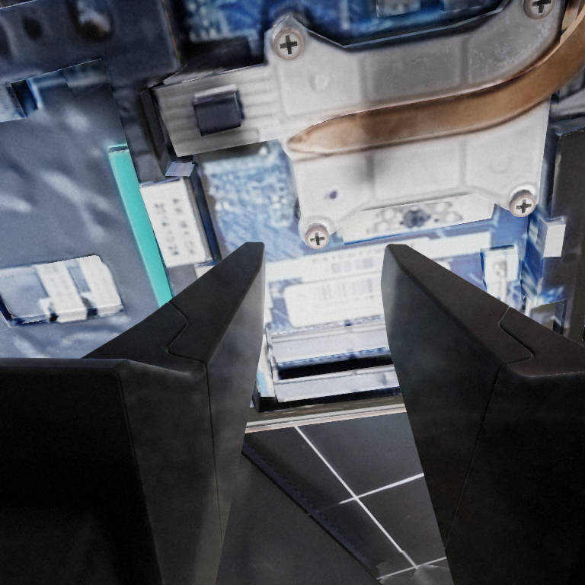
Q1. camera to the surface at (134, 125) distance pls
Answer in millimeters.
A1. 117

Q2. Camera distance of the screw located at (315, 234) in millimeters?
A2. 133

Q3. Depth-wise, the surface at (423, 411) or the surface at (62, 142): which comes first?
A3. surface at (423, 411)

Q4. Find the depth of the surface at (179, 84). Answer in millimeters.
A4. 114

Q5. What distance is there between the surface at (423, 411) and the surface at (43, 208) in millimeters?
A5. 109

